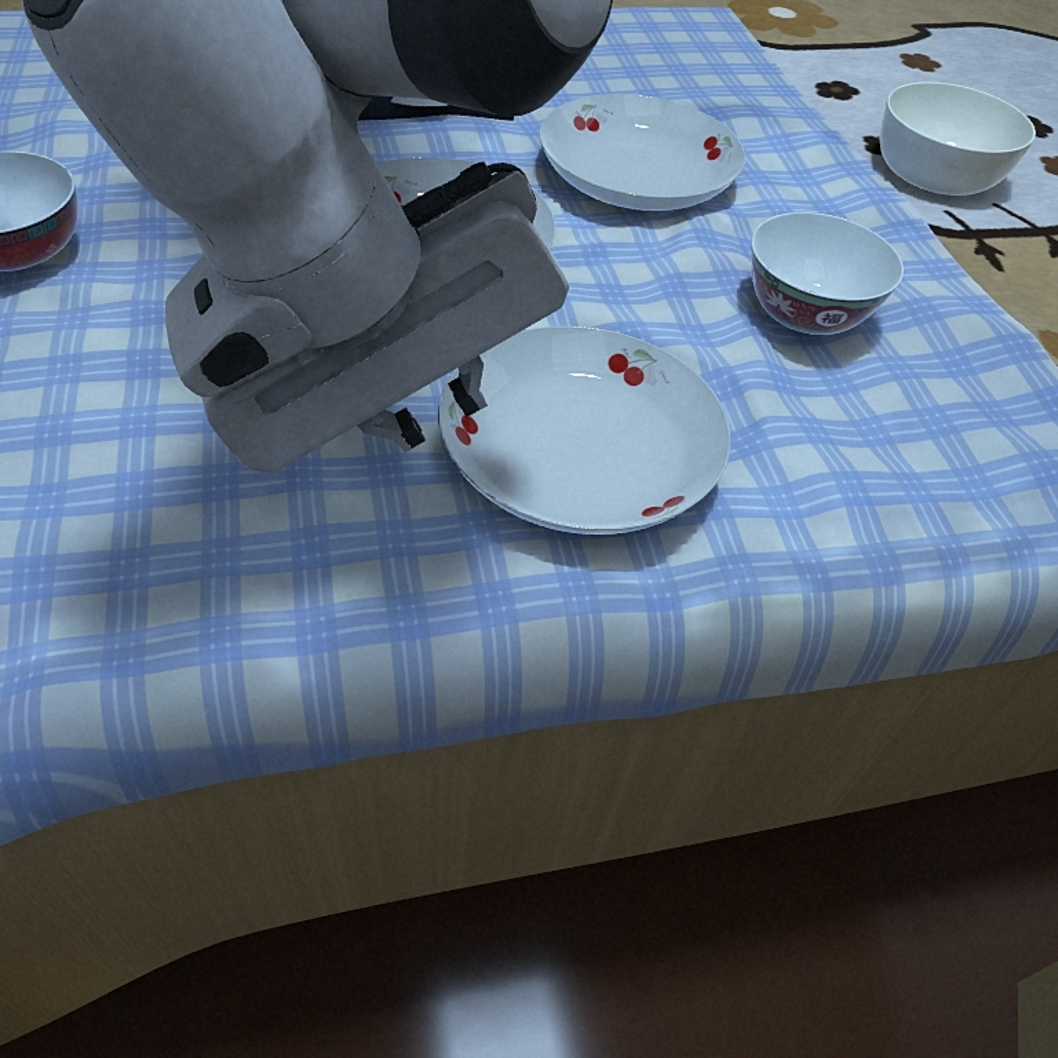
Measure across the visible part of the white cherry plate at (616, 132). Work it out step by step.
Actual span ~ 18.8 cm
Opposite edges: (540, 140), (743, 165)
Apparent span = sqrt((743 - 540)**2 + (165 - 140)**2) = 205 px
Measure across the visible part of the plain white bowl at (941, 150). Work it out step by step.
Actual span ~ 12.9 cm
Opposite edges: (883, 117), (1019, 162)
Apparent span = sqrt((1019 - 883)**2 + (162 - 117)**2) = 143 px
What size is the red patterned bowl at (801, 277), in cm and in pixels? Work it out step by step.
Actual span ~ 11.5 cm
Opposite edges: (752, 273), (903, 273)
Apparent span = 903 - 752 = 151 px
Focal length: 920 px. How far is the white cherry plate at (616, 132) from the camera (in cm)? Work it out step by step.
Distance = focal length * actual span / apparent span = 920 * 18.8 / 205 = 84.4 cm
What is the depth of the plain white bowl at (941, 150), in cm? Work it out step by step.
Distance = focal length * actual span / apparent span = 920 * 12.9 / 143 = 83.0 cm
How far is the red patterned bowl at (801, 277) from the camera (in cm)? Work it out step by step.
Distance = focal length * actual span / apparent span = 920 * 11.5 / 151 = 70.1 cm
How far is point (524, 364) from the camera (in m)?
0.65
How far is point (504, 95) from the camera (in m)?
0.35
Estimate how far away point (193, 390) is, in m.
0.43
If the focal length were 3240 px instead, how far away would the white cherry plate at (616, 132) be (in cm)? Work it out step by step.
Distance = focal length * actual span / apparent span = 3240 * 18.8 / 205 = 297.1 cm
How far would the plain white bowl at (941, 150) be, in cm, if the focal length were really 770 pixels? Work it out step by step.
Distance = focal length * actual span / apparent span = 770 * 12.9 / 143 = 69.5 cm
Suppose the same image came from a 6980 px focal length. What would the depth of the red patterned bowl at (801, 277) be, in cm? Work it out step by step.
Distance = focal length * actual span / apparent span = 6980 * 11.5 / 151 = 531.6 cm
